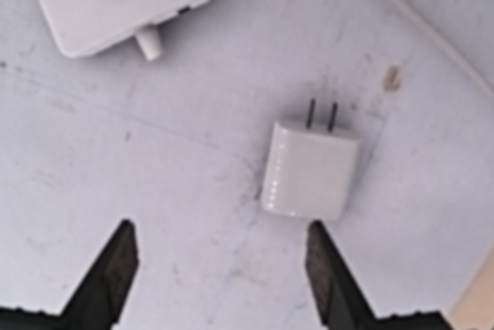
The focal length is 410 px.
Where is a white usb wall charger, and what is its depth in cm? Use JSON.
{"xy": [320, 183], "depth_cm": 21.5}
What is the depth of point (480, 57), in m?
0.22
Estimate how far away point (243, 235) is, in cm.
25.6
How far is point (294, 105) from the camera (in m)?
0.23
